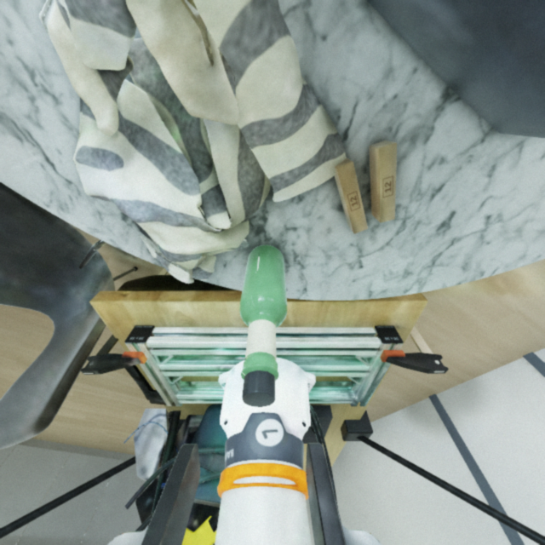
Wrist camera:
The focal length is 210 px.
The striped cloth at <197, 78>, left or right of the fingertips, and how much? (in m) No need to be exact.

0.04 left

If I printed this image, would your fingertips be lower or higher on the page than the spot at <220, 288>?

lower

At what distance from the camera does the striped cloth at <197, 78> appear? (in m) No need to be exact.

0.13

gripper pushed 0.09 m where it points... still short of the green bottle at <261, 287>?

yes

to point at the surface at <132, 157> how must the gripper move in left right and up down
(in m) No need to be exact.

0.12 left; 0.17 up

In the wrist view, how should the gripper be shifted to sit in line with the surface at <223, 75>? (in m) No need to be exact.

0.02 left; 0.19 up

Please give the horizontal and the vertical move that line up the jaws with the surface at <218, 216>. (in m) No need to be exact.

0.04 left; 0.11 up

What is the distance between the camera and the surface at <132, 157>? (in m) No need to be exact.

0.19

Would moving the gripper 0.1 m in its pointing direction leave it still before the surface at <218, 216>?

yes

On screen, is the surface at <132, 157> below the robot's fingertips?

no

